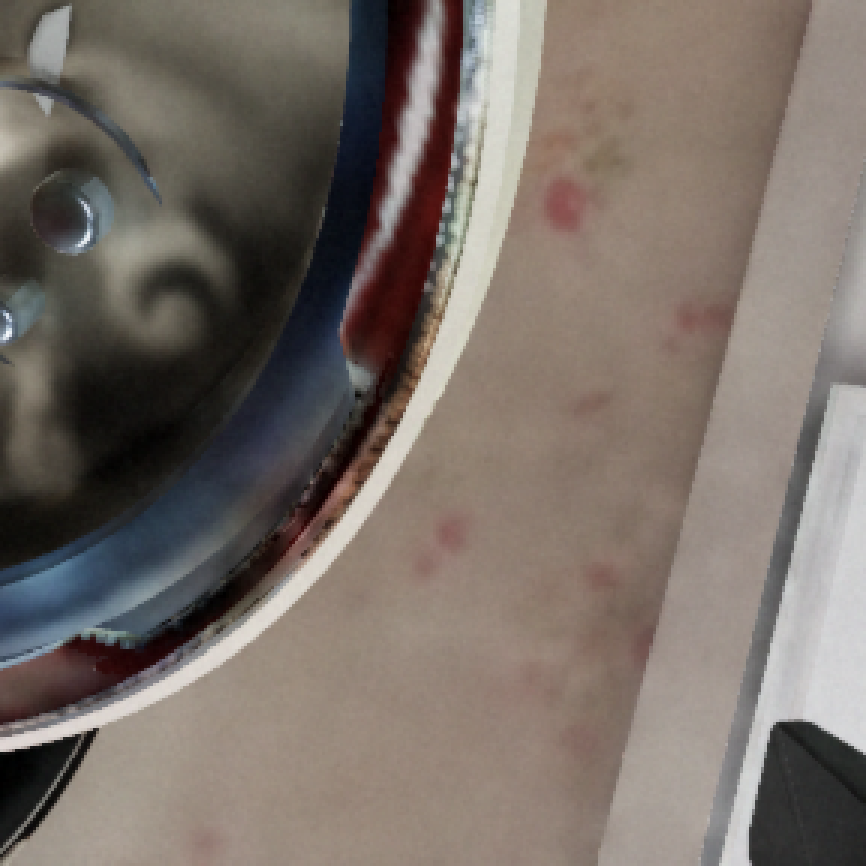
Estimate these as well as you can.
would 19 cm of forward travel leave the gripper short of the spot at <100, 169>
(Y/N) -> N
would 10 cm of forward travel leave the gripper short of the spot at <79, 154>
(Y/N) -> Y
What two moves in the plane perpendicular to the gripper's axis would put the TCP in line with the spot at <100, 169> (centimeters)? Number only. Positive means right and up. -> (-2.3, 1.4)
